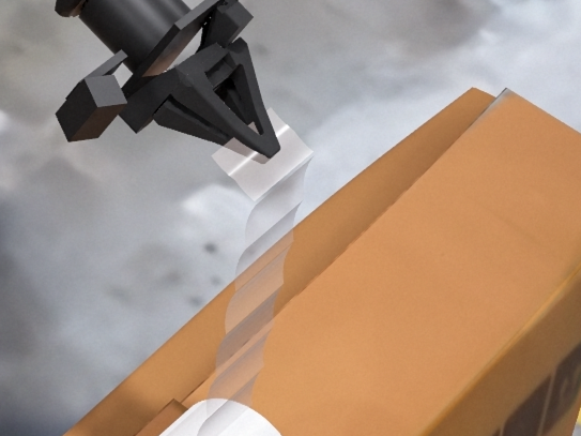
Give the depth of the point at 71,424 relative to the camera.
=> Roughly 4.07 meters.
The point at 351,189 and the tape at 253,326: which one is nearer to the camera?
=> That's the tape at 253,326.
is the camera less than 9.5 meters away from the point at 375,104
=> yep
Taking 3 meters as the threshold, is the point at 130,302 beyond it from the camera?
=> yep
